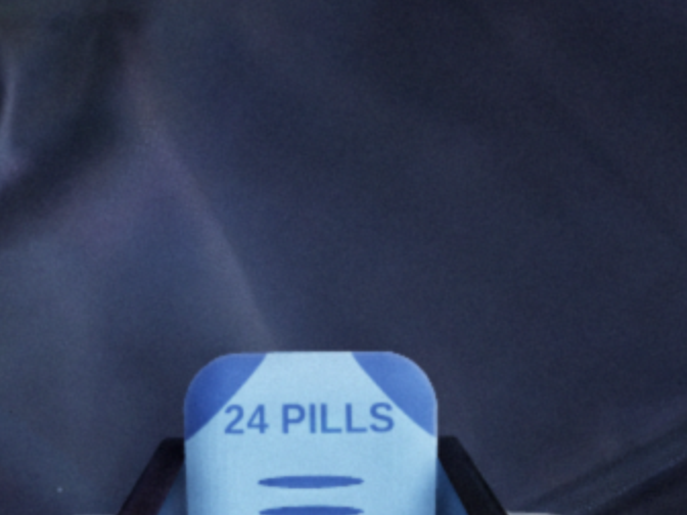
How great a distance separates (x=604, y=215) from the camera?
0.178 meters

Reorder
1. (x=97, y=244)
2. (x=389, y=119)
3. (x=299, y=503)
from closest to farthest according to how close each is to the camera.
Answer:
(x=299, y=503) < (x=97, y=244) < (x=389, y=119)

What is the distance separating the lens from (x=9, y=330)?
14.9cm

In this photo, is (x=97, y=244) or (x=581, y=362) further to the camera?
(x=581, y=362)

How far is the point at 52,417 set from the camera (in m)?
0.163

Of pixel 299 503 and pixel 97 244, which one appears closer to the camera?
pixel 299 503

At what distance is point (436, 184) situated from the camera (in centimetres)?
17.6

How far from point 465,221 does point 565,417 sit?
0.231 ft

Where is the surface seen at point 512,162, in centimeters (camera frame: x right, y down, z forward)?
(4.7, -2.6, 17.6)

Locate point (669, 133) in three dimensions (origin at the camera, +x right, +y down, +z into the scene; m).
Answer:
(0.086, -0.032, 0.169)

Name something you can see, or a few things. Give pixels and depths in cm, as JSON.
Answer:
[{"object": "light blue box", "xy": [338, 499], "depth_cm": 9.4}]

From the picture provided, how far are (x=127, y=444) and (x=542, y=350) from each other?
12.6 cm

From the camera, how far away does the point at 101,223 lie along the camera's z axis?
15.1 cm

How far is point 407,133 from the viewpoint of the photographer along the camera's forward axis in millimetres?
173

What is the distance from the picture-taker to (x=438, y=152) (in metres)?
0.175

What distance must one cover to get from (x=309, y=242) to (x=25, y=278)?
0.074 meters

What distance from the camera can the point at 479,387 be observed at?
18.8 cm

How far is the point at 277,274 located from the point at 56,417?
73 millimetres
